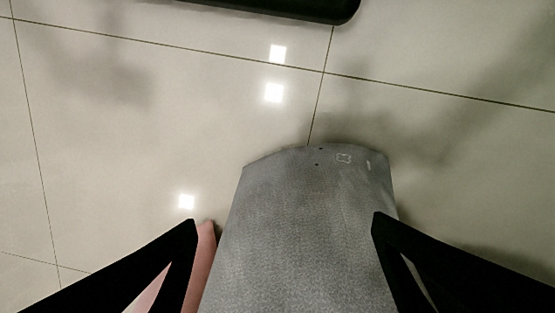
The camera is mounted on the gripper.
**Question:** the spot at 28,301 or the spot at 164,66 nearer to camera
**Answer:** the spot at 164,66

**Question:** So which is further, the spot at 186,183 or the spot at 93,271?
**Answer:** the spot at 93,271

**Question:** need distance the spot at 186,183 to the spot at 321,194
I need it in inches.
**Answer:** 13.3 in

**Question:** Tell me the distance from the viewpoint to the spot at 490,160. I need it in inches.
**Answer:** 15.9 in

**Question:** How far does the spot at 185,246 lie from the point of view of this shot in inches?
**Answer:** 3.9 in

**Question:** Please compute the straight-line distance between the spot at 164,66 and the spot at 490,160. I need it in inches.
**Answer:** 24.6 in

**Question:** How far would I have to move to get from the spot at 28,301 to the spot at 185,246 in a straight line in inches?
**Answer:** 39.2 in

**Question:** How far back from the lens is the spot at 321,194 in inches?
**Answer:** 10.5 in

